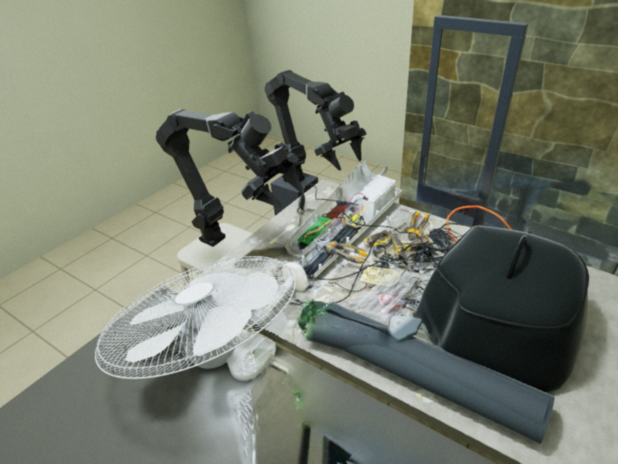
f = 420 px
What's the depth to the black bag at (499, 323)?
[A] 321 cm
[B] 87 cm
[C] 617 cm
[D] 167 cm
[B]
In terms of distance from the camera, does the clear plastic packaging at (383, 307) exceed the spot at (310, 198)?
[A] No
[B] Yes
[A]
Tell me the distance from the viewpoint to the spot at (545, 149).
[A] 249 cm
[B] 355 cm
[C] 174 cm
[C]
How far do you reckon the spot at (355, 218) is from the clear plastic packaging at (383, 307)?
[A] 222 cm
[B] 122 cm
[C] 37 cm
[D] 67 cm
[C]
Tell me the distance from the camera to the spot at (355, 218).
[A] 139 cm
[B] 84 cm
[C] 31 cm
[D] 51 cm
[A]
